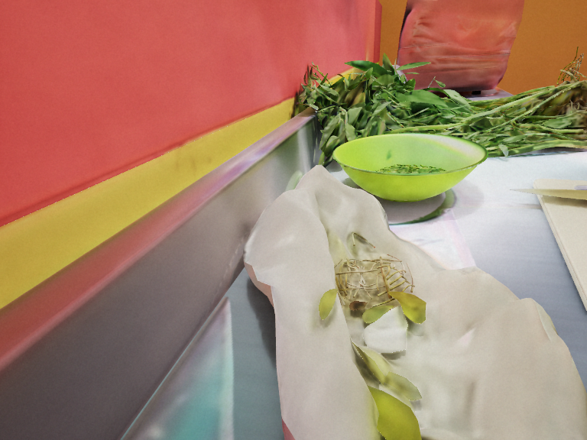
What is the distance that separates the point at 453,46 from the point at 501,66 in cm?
15.9

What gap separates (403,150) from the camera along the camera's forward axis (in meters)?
0.477

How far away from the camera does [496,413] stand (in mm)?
148

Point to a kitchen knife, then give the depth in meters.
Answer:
(549, 191), 0.350 meters

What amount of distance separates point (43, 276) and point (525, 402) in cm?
24.9

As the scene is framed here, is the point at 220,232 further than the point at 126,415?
Yes

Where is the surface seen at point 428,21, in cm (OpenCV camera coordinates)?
(42.3, -62.2, 100.6)

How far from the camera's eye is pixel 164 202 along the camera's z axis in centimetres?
24.5

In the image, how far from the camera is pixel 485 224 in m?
0.336

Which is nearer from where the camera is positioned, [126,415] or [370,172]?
[126,415]

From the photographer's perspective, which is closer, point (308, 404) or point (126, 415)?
point (308, 404)

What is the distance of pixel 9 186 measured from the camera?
16.2 cm

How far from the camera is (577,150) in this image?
51.2 centimetres

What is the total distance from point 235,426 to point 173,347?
0.067 metres

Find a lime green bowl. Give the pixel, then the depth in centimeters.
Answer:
[455, 152], 42.8 centimeters

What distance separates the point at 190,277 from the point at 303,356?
10.4cm

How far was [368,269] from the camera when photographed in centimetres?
28.3

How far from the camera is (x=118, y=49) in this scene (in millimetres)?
216

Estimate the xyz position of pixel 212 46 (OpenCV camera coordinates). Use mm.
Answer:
(-81, -172, 318)
